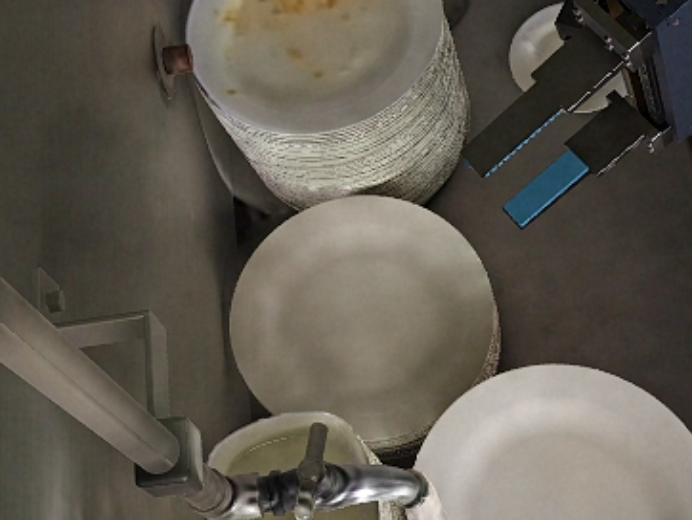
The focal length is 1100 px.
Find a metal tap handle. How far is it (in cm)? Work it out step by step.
Pixel: (306, 492)
Endpoints: (297, 519), (324, 424)
Size in pixels = sqrt((324 - 297)^2 + (519 - 424)^2) = 99 px
Real size: about 5.2 cm
Distance = focal length * real size / size in pixels = 1100 * 5.2 / 99 = 57.8 cm
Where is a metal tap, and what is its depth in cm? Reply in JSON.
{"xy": [337, 486], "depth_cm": 60.3}
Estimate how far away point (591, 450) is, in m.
0.925
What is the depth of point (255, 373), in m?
1.037
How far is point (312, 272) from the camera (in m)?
1.089
